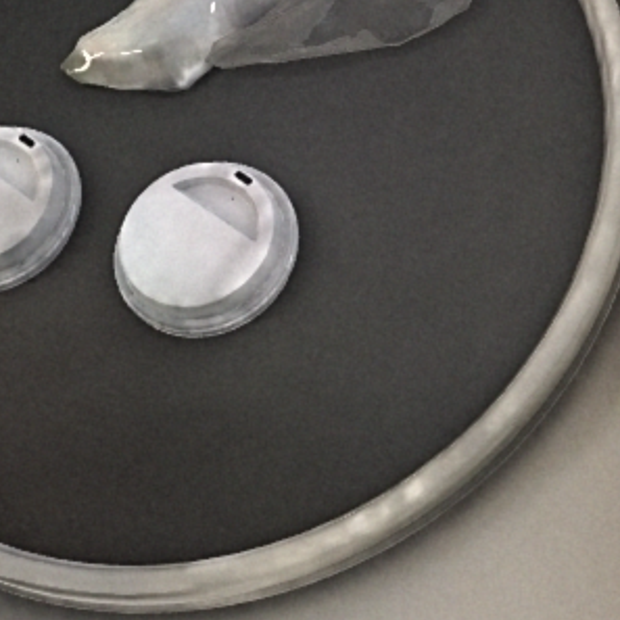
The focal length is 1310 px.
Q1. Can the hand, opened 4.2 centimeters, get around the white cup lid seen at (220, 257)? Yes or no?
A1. No

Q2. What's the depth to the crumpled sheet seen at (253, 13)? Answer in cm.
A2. 65.5 centimeters

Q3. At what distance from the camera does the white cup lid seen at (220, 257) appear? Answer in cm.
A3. 60.8 centimeters

